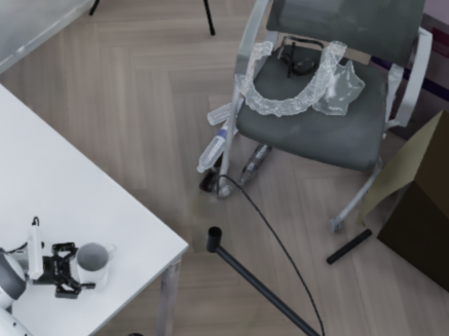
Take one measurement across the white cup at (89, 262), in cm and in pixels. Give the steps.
Physical span ≈ 8.8 cm
Edge pixels: (76, 258), (107, 269)
Span in the image = sqrt((107 - 76)^2 + (269 - 258)^2) = 33 px
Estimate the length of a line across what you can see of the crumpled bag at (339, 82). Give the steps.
Physical span ≈ 15.7 cm
Edge pixels: (316, 78), (363, 87)
Span in the image = sqrt((363 - 316)^2 + (87 - 78)^2) = 48 px
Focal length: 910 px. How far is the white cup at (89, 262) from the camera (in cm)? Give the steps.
Depth = focal length * physical span / span in the image = 910 * 8.8 / 33 = 242.7 cm
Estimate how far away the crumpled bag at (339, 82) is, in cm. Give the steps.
Depth = focal length * physical span / span in the image = 910 * 15.7 / 48 = 297.6 cm
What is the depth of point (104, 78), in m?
3.698
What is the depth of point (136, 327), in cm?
309.1
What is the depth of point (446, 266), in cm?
306.8
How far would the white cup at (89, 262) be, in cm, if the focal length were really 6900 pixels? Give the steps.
Depth = focal length * physical span / span in the image = 6900 * 8.8 / 33 = 1840.0 cm
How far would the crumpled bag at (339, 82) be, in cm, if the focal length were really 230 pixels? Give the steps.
Depth = focal length * physical span / span in the image = 230 * 15.7 / 48 = 75.2 cm
